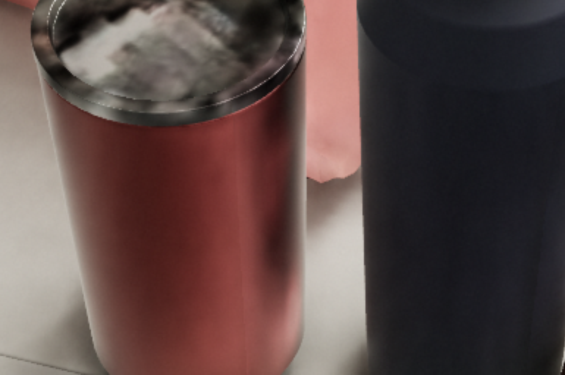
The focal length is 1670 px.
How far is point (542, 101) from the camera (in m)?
0.457
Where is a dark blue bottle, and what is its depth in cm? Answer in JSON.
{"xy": [463, 3], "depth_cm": 44.6}
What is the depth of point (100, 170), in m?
0.505
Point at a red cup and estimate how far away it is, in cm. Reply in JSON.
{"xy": [173, 53], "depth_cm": 50.3}
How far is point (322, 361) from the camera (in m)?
0.593
